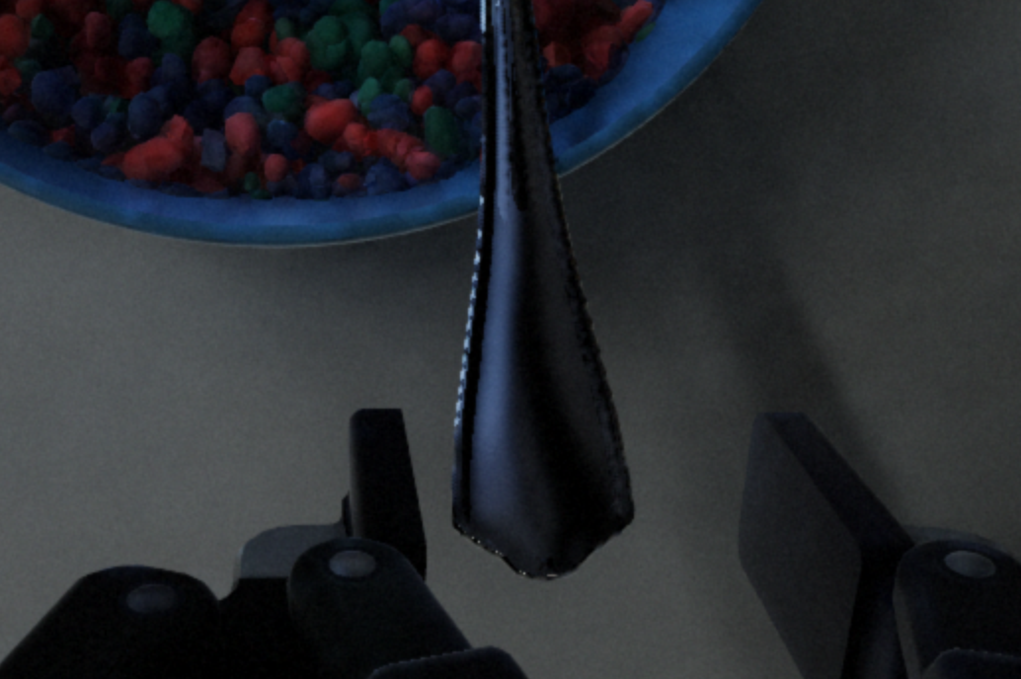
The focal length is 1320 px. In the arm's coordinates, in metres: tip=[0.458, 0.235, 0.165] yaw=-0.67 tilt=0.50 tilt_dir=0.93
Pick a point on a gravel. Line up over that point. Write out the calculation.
Gravel: at (30, 66)
Going straight down, the gripper lands at: (498, 496)
Gap right in the picture ≈ -0.078 m
Gap up in the picture ≈ 0.067 m
Picture right, in the arm's axes = (cos(yaw), sin(yaw)) = (cos(-0.67), sin(-0.67)) = (0.784, -0.621)
Picture up, in the arm's axes = (-sin(yaw), cos(yaw)) = (0.621, 0.784)
Move = gap right * picture right + gap up * picture up = -0.078 * (0.784, -0.621) + 0.067 * (0.621, 0.784) = (-0.020, 0.101) m
Target = tip + move = (0.458, 0.235) + (-0.020, 0.101) = (0.438, 0.336) m
Length of the move = sqrt((-0.020)^2 + 0.101^2) = 0.103 m
Lined up before the move (within 0.02 m)? 0.103 >= 0.02, so no
